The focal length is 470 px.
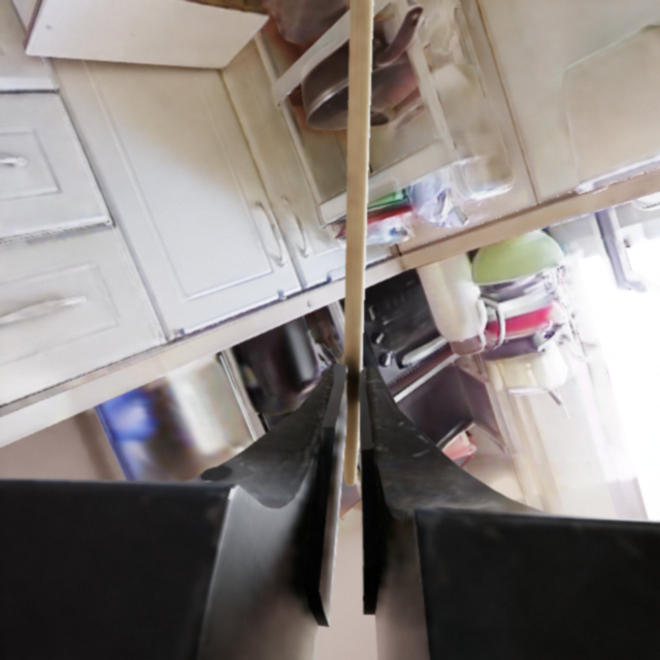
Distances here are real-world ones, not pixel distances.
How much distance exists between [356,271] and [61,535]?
110mm

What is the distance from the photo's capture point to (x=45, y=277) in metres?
0.695

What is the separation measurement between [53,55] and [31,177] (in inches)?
7.70

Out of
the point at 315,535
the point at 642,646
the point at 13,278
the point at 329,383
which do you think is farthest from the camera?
the point at 13,278

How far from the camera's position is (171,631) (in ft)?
0.084

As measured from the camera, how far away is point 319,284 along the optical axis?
1.059m

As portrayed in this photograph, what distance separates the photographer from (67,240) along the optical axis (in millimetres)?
721

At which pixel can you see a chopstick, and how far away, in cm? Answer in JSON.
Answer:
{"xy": [354, 305], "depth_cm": 13.5}

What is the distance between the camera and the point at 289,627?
0.061 meters

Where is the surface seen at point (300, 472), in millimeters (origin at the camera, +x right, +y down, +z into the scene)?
(-5, 22, 73)

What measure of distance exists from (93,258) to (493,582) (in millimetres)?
821

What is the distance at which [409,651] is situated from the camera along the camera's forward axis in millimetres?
36

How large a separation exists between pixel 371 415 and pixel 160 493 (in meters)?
0.072

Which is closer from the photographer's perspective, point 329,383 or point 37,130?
point 329,383

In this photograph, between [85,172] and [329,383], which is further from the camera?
[85,172]

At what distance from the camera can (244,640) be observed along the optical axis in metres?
0.036

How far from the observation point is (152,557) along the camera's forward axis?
0.091ft

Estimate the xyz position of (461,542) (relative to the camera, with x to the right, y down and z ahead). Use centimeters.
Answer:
(0.8, 1.3, 2.8)
